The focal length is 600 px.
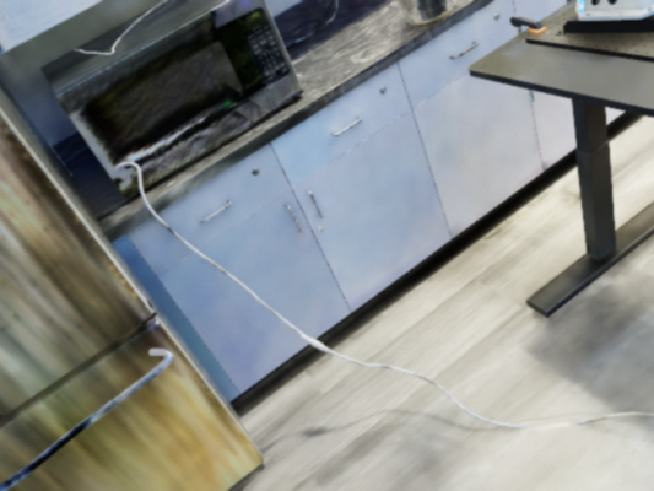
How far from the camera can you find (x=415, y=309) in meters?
2.204

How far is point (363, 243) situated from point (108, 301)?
93.0cm

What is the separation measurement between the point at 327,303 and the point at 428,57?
0.889 m

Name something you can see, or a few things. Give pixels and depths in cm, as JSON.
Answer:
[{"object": "cupboard door", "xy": [358, 205], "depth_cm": 200.5}, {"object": "microwave", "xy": [162, 61], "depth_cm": 157.8}, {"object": "drawer", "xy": [232, 206], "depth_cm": 177.3}]

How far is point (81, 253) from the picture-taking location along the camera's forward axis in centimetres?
135.9

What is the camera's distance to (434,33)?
6.183 feet

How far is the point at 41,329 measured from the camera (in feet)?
4.523

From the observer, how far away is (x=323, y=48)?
6.824 feet

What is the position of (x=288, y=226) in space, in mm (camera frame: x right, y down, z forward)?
(-121, -60, 1899)

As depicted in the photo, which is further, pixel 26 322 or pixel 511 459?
pixel 511 459

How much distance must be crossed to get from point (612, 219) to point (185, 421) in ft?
4.800

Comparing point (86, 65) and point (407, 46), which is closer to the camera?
point (86, 65)

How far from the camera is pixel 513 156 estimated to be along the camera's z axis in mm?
2284

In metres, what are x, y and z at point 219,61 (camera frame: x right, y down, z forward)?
(-0.299, -0.507, 1.649)

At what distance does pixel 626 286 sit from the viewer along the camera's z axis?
1.949m

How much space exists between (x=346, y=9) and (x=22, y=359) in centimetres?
170.5

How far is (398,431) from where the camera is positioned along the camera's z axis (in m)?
1.838

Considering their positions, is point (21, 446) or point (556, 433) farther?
point (556, 433)
